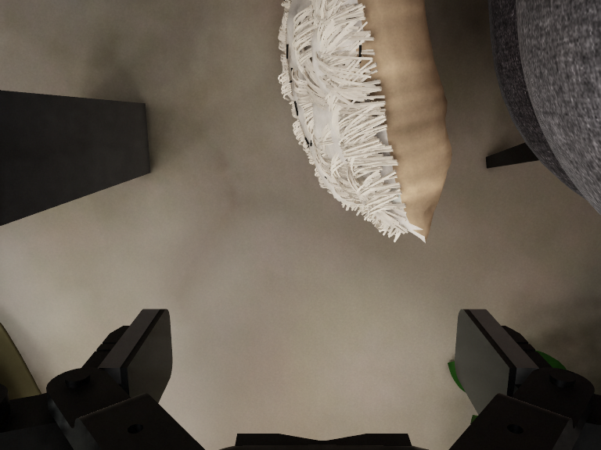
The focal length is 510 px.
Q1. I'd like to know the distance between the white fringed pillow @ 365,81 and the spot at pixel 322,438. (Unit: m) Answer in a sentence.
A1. It comes to 0.875 metres.

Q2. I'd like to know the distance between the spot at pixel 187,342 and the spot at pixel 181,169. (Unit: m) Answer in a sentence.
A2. It comes to 0.386 metres.

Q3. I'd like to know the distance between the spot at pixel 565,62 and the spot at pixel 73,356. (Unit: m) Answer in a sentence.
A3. It comes to 1.109 metres.

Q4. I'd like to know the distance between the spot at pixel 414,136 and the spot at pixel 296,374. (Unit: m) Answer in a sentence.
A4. It comes to 0.702 metres.

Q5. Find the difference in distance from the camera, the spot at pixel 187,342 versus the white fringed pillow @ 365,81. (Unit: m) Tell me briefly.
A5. About 0.520 metres.

